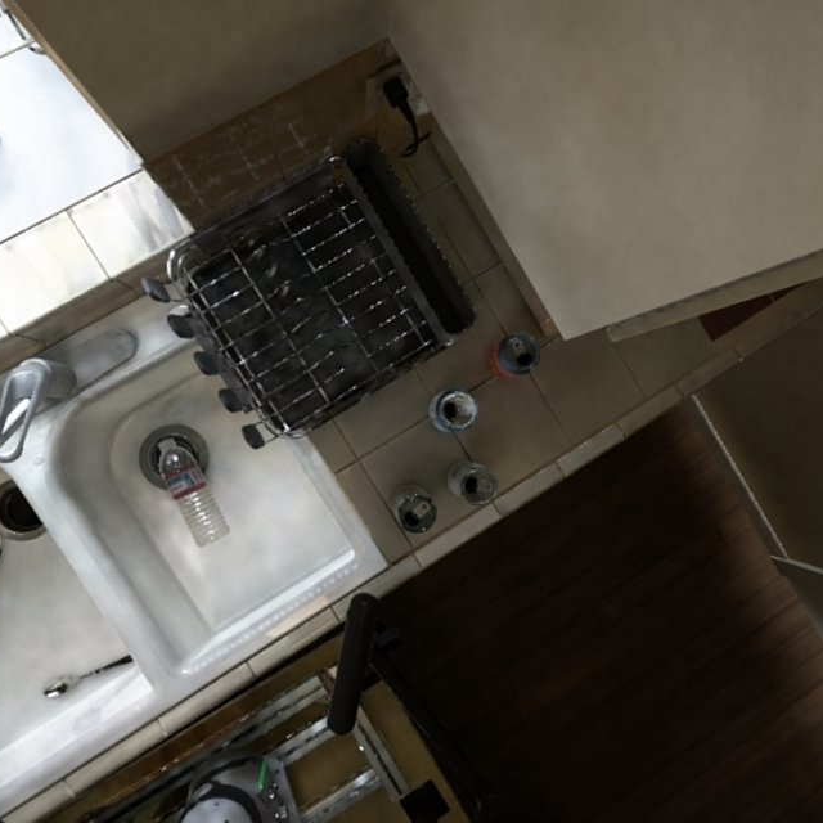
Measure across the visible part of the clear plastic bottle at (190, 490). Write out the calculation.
Actual span: about 18.7 cm
Edge pixels: (168, 446), (215, 541)
Apparent span = sqrt((215 - 168)^2 + (541 - 446)^2) = 106 px
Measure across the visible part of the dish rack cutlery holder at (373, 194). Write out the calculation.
Actual span: about 32.3 cm
Edge pixels: (351, 144), (462, 335)
Apparent span = sqrt((462 - 351)^2 + (335 - 144)^2) = 221 px
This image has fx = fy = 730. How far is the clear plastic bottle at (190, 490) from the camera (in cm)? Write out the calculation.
Depth = focal length * actual span / apparent span = 730 * 18.7 / 106 = 128.8 cm
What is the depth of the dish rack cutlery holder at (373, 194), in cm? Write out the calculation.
Depth = focal length * actual span / apparent span = 730 * 32.3 / 221 = 106.7 cm
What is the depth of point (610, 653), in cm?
218.9
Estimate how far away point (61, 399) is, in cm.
109.3
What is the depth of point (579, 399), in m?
1.236
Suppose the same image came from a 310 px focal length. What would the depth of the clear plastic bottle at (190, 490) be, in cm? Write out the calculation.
Depth = focal length * actual span / apparent span = 310 * 18.7 / 106 = 54.7 cm
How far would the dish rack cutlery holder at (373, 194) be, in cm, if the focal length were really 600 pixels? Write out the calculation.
Depth = focal length * actual span / apparent span = 600 * 32.3 / 221 = 87.7 cm
